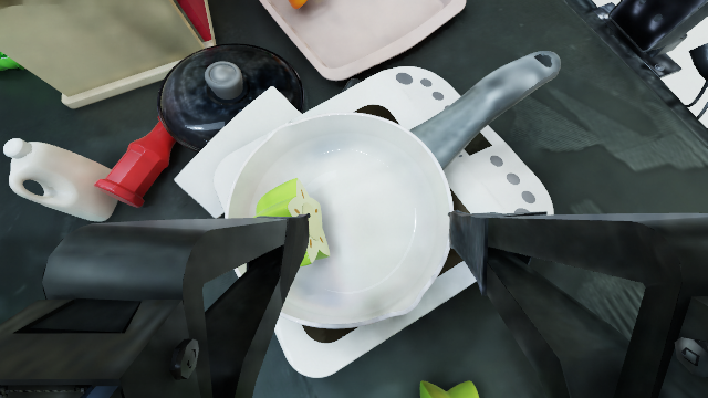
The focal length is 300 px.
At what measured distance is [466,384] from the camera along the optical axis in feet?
0.557

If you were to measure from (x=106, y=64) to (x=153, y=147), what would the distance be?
4.20 inches

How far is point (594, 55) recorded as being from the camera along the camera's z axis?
0.799ft

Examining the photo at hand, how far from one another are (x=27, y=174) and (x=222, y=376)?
224 mm

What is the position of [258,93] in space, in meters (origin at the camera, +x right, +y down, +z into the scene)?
(-0.077, -0.085, 0.244)

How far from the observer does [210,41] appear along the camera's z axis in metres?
0.285

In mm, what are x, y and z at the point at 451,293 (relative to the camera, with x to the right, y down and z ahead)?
(52, 50, 160)

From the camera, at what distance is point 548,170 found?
21.4 centimetres

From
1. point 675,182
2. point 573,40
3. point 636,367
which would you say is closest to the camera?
point 636,367

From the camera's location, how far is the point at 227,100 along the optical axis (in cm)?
23.8

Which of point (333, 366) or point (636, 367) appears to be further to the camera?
point (333, 366)

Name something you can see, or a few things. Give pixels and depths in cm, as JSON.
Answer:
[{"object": "cooking vessel", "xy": [333, 156], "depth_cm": 19.3}, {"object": "black toy pot lid", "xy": [183, 95], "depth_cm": 23.8}]

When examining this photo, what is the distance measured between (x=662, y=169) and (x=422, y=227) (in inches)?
7.03

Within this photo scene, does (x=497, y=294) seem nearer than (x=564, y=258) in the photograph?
No

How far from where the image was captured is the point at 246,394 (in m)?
0.068

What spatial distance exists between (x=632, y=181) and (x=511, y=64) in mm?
127

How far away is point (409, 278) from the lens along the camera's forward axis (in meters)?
0.156

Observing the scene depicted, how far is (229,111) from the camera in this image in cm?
23.5
